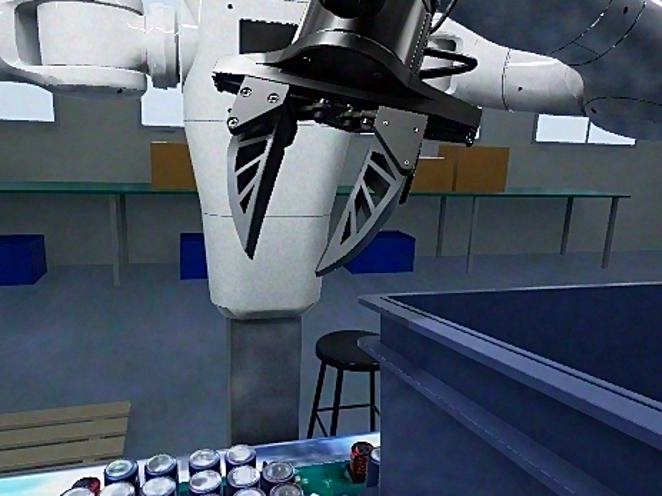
- In terms of distance to the camera, which is greater: point x=571, y=495 or the capacitor @ x=203, y=482?
- The capacitor @ x=203, y=482, I'd say.
- Tell me the distance between the camera and point x=632, y=117. Report lengths in inches.
- Close to 18.4 in.
- Point x=218, y=83 and point x=220, y=150: how much farther off is the second one (inches)?
- That's about 11.5 in.
